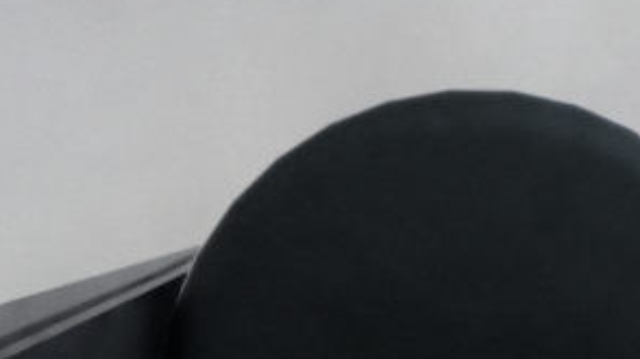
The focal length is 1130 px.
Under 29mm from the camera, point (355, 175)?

no

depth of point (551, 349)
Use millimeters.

~70mm

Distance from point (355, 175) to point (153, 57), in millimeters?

~105mm

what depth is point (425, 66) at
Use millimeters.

~166mm

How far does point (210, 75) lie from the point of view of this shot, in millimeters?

~170mm

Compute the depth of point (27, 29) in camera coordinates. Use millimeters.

~172mm

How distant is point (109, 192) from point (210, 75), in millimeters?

~23mm

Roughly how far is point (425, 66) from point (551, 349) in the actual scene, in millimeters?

~100mm

